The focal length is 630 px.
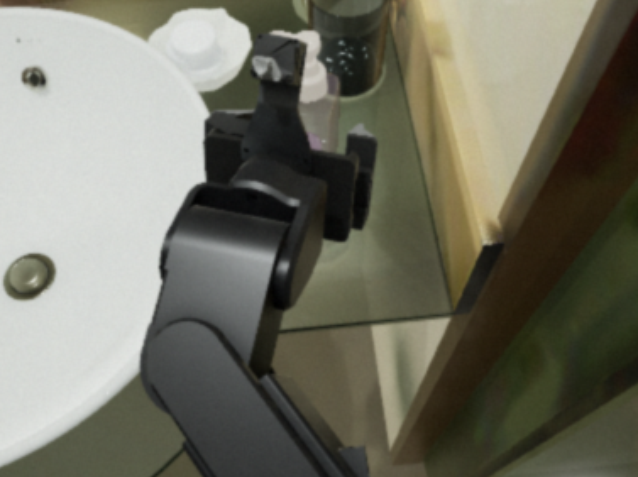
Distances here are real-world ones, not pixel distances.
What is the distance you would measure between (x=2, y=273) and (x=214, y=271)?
0.405m

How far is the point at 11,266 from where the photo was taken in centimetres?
63.5

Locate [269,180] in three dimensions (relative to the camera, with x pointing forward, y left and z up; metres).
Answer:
(0.366, 0.029, 0.034)

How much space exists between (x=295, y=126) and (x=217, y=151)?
0.061m

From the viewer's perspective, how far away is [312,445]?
0.302 m

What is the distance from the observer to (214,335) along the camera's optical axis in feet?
1.016

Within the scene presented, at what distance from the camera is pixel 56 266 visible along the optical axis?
635 millimetres

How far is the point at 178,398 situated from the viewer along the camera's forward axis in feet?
1.001

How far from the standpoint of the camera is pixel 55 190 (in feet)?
2.152

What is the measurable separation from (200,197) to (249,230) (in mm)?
52

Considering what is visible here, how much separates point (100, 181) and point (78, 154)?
39 mm

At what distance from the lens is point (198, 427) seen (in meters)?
0.301

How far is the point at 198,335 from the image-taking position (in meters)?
0.311

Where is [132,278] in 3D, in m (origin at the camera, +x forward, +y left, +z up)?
(0.587, 0.175, -0.037)

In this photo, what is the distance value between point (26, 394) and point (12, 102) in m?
0.307

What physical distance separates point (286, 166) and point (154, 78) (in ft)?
0.882

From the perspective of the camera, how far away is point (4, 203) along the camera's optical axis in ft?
2.145

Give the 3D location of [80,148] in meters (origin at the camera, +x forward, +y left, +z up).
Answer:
(0.651, 0.248, 0.095)
